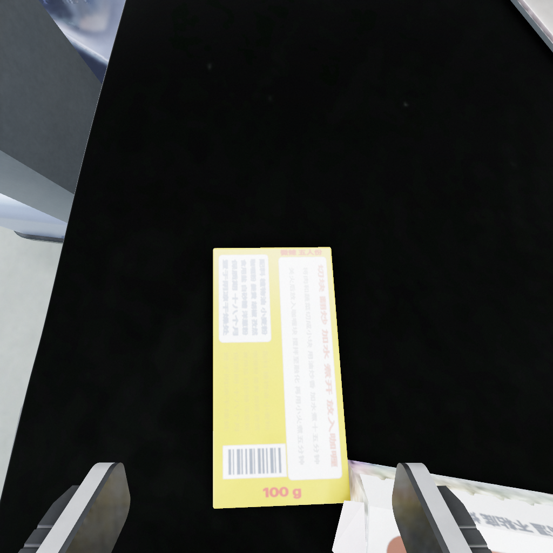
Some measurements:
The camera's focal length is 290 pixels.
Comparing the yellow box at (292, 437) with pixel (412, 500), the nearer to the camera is pixel (412, 500).
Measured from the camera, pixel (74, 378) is 7.3 inches away.
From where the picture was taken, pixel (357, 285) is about 7.6 inches away.
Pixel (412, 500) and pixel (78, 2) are 21.9 inches apart.
